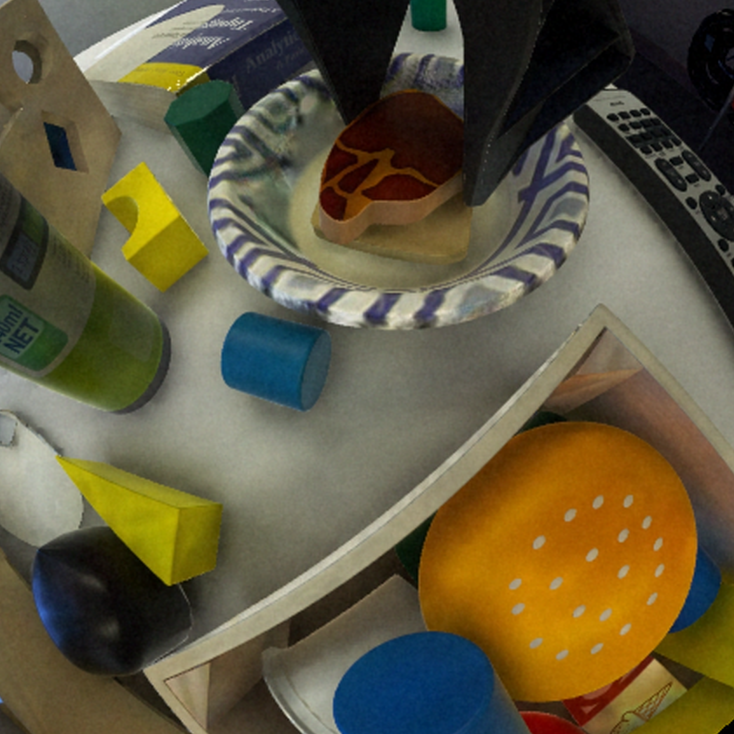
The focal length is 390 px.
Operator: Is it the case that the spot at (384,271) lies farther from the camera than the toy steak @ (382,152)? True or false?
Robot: True
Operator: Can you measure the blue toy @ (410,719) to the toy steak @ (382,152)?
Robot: 15.7 cm
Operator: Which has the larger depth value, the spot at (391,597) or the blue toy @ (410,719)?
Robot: The spot at (391,597)
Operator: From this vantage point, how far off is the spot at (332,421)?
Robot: 13.5 cm
